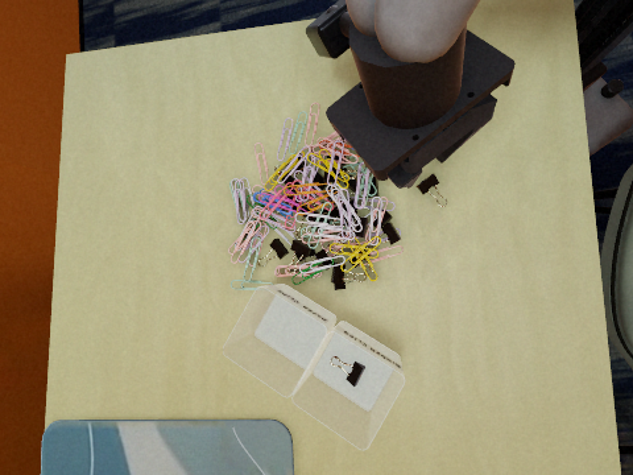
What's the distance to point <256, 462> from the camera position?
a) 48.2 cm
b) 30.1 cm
b)
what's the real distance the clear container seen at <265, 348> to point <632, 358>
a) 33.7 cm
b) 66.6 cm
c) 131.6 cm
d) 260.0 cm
b)
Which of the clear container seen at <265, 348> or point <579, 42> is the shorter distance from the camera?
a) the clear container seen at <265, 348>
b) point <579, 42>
a)
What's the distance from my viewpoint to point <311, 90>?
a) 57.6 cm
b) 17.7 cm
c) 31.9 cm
c)
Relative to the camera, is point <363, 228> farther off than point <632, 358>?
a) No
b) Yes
a)
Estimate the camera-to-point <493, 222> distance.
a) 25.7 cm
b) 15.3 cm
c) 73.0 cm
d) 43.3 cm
a)
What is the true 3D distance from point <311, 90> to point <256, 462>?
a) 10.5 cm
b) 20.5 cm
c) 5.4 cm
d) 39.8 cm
d)
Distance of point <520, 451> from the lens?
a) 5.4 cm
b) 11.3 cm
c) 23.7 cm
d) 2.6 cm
c)
